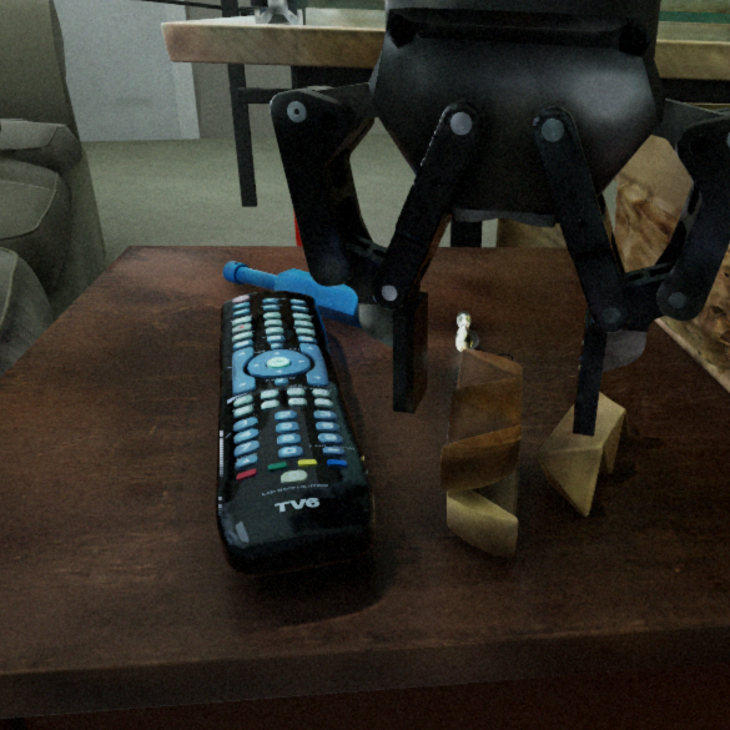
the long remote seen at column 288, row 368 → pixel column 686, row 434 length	174mm
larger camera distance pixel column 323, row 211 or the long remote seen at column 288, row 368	the long remote seen at column 288, row 368
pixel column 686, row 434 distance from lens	306mm
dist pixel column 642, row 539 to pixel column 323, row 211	155mm
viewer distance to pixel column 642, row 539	246mm
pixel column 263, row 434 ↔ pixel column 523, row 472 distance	102mm
